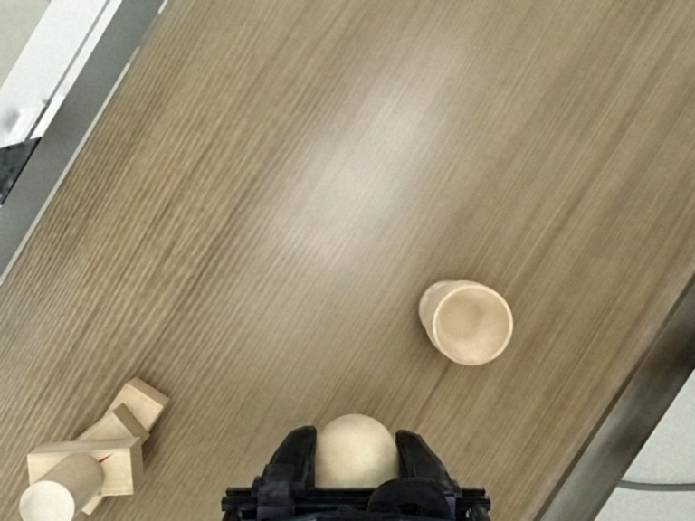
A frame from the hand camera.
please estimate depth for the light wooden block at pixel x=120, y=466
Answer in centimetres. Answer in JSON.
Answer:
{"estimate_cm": 25.7}
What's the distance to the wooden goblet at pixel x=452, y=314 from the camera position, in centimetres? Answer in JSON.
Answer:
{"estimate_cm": 27.0}
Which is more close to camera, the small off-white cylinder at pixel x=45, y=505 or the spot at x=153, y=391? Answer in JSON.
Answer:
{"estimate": "small off-white cylinder at pixel x=45, y=505"}
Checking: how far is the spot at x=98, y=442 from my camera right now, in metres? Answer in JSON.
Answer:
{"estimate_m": 0.266}
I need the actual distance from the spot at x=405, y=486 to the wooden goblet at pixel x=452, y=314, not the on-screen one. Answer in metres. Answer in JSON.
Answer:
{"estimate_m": 0.139}
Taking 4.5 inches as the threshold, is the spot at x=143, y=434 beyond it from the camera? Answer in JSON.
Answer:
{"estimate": true}
